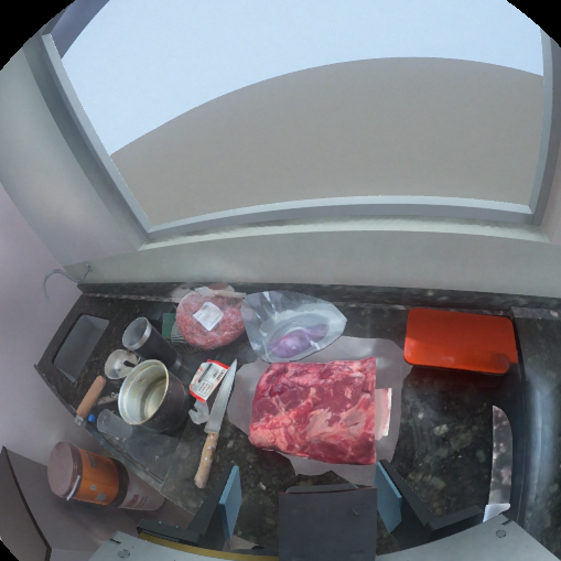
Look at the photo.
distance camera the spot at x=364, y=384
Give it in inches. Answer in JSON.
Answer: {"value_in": 16.3}
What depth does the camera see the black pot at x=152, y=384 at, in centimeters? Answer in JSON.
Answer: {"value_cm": 62.6}
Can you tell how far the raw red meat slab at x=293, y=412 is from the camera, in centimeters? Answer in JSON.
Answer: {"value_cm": 43.0}
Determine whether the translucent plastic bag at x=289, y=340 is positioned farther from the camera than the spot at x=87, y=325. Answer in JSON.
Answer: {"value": false}
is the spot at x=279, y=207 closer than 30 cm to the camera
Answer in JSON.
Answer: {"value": false}
